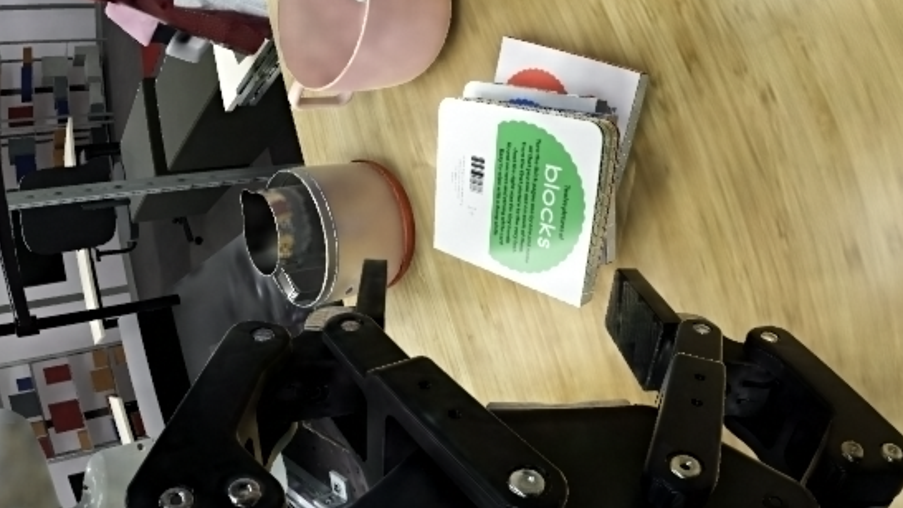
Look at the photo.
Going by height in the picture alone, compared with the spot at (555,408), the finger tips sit higher.
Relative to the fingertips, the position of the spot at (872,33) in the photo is higher.
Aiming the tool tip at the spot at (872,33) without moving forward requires 19 centimetres to the right and 9 centimetres up.
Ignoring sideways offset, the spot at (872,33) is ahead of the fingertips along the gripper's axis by 4 centimetres.
